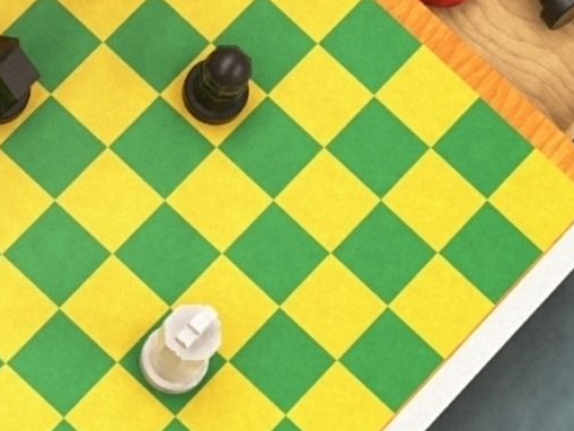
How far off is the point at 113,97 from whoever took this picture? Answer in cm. 120.4
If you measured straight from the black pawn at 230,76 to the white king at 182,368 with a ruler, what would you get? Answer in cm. 9.9
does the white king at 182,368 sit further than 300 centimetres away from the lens no
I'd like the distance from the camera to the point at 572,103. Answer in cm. 127.5
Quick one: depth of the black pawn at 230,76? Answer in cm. 117.8
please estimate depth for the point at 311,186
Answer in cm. 120.9
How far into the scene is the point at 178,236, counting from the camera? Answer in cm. 119.5
